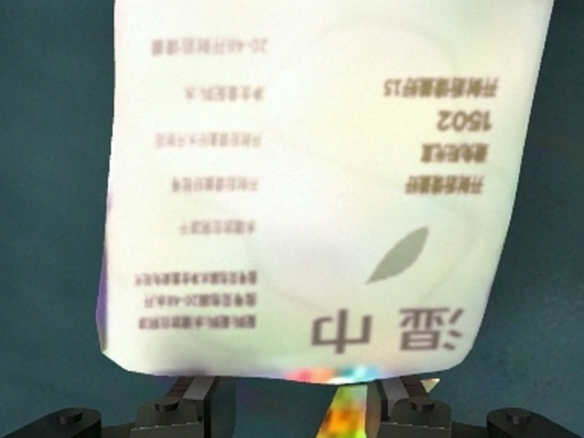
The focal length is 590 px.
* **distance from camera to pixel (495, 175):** 132 millimetres
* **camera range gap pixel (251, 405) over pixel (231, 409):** 32 millimetres
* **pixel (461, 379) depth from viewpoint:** 192 millimetres
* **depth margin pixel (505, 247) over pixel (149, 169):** 47 millimetres
